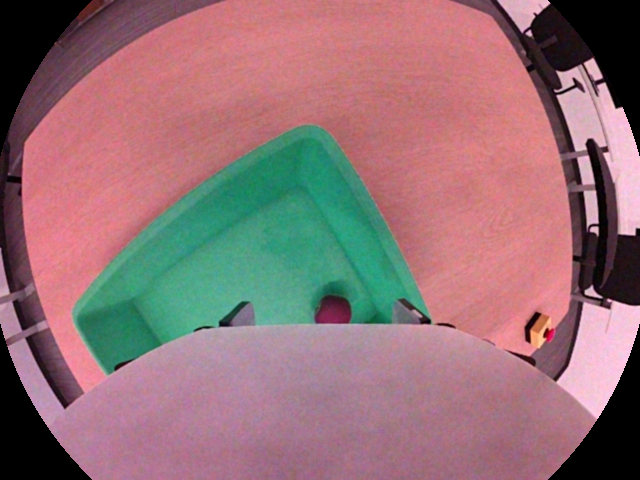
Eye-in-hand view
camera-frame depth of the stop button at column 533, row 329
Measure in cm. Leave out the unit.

38.3

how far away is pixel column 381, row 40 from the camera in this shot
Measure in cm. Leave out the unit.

31.7

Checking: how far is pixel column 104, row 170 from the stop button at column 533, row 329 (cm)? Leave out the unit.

104.1

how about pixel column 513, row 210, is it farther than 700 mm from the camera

No.

